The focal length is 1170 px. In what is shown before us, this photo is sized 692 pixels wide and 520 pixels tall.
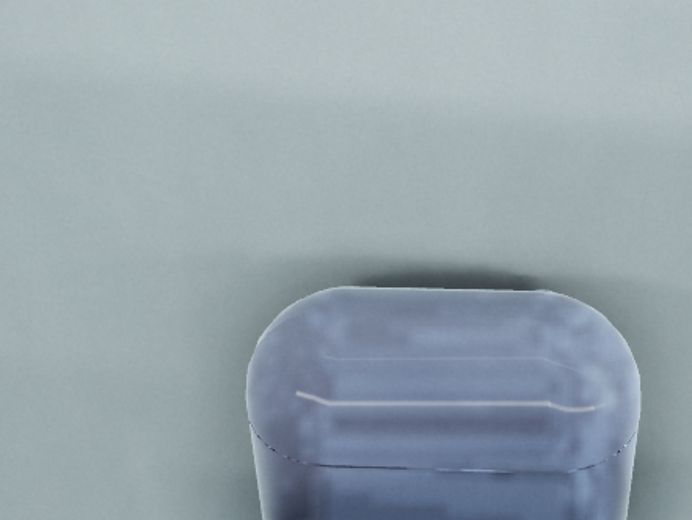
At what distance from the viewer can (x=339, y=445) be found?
0.127 metres

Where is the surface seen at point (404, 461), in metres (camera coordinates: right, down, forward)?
(0.006, 0.022, 0.127)

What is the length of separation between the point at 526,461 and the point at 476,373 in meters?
0.011

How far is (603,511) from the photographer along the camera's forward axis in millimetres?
132

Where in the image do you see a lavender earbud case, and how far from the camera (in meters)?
(463, 486), 0.129 meters

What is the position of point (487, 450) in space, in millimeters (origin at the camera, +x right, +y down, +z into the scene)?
(15, 20, 125)

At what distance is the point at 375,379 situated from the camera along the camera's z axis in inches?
4.92

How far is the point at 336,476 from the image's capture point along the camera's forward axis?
130mm

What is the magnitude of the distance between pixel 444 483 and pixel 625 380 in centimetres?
2.3

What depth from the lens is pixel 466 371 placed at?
0.124 meters

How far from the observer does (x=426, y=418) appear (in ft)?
0.409

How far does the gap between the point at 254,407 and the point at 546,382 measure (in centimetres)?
3.3

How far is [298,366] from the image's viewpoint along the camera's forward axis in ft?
0.417

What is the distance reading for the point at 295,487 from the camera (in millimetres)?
133
